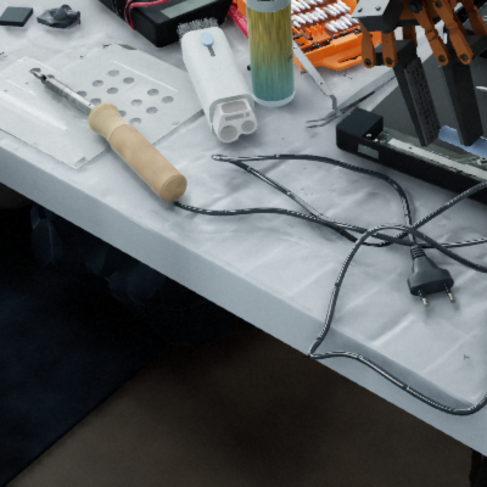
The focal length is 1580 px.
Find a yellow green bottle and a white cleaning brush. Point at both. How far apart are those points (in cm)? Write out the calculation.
Yellow green bottle: pixel (272, 46), depth ≈ 125.8 cm
White cleaning brush: pixel (218, 73), depth ≈ 127.6 cm
Gap across the image ≈ 4.7 cm
Depth gap = 127.6 - 125.8 = 1.8 cm
Total distance = √(gap across the image² + depth gap²) = √(4.7² + 1.8²) = 5.0 cm
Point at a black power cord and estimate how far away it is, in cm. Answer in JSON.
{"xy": [436, 281], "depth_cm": 111.0}
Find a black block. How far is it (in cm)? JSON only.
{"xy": [7, 16], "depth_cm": 141.9}
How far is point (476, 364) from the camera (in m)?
1.063
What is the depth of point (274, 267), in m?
1.149
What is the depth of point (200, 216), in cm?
119.8
